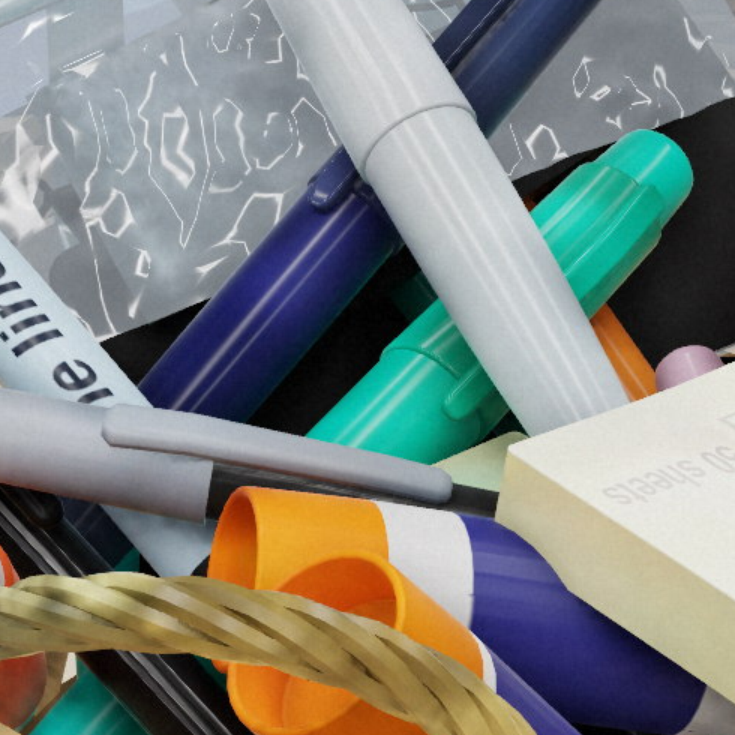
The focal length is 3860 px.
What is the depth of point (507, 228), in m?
0.389
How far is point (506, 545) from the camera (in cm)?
35.9
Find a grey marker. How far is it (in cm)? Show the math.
Position in the image: (480, 210)
Opposite edges: (356, 167), (470, 105)
Size in the image = √((470 - 356)² + (167 - 105)²) = 130 px
Real size ≈ 1.3 cm
Depth = focal length · real size / size in the image = 3860 · 1.3 / 130 = 38.6 cm
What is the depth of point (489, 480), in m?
0.387
